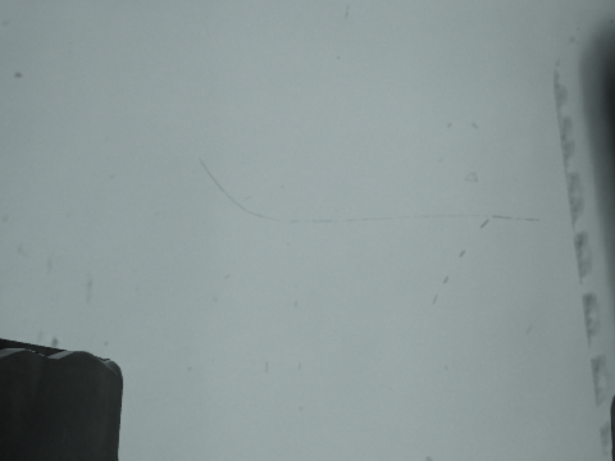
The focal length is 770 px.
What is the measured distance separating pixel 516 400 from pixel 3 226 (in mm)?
245

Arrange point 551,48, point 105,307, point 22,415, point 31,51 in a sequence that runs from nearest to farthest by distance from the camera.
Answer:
point 22,415 → point 105,307 → point 31,51 → point 551,48

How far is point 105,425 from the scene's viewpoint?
84mm

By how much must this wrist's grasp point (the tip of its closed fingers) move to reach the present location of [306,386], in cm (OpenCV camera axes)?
(-0.7, 5.6, 25.6)

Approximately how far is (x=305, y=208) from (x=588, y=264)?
0.14 meters

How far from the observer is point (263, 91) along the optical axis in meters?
0.38

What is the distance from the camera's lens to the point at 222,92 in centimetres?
37.3

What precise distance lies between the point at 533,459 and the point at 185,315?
0.560 ft

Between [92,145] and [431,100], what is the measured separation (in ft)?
0.54

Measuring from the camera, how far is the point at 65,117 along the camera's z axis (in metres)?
0.36

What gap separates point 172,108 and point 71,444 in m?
0.31

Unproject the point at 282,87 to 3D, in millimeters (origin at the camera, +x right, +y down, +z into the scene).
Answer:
(-12, -70, 377)

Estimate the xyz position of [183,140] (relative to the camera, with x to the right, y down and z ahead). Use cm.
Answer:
(-5.8, -4.3, 36.4)

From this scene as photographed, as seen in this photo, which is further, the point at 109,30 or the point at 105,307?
the point at 109,30

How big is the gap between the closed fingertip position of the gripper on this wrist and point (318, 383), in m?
0.26

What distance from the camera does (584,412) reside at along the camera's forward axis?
1.166ft

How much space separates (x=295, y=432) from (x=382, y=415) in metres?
0.04

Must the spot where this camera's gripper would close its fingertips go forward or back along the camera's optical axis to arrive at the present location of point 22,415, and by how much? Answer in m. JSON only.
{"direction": "back", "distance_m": 0.025}

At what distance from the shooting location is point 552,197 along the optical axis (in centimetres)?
38.0

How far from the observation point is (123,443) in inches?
12.91

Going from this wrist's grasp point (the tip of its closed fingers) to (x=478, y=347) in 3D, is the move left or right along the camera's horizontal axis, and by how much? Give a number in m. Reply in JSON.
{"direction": "right", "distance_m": 0.073}

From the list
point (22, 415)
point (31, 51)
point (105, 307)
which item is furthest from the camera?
point (31, 51)

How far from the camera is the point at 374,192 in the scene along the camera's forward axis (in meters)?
0.37

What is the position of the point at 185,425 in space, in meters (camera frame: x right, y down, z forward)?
(-0.053, 0.084, 0.333)

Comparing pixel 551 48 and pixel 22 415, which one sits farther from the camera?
pixel 551 48

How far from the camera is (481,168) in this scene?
379mm

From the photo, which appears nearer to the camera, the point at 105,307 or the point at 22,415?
the point at 22,415
